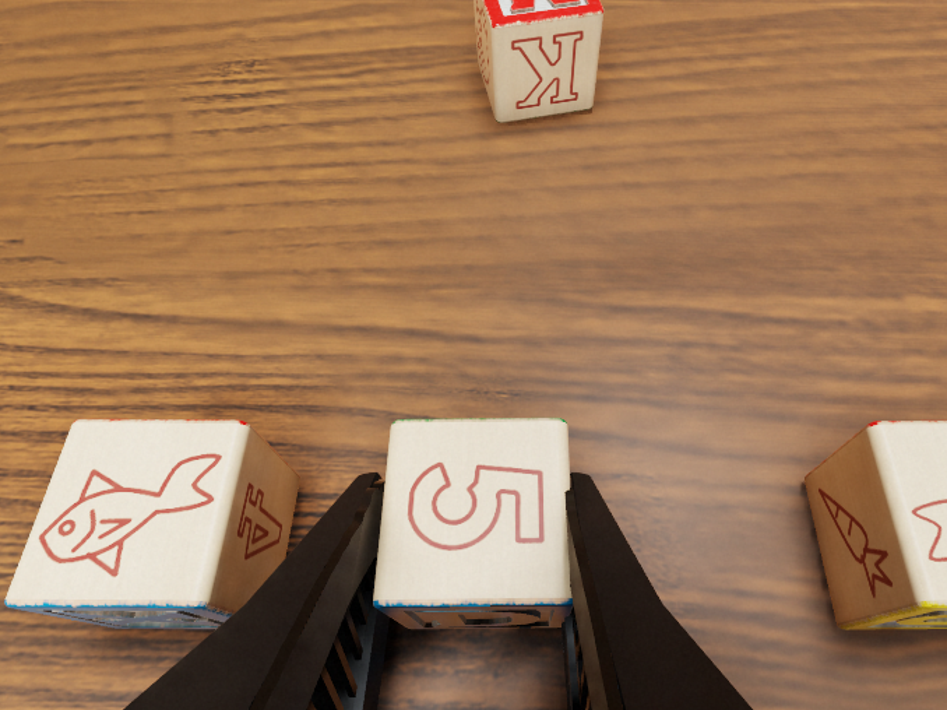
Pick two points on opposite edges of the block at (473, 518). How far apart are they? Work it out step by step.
Physical size ≈ 3.8 cm
Opposite edges: (473, 418), (473, 628)
Size in the image = 628 − 418 = 210 px
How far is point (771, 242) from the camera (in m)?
0.161
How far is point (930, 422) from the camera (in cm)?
10.4
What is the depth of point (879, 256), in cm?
15.9
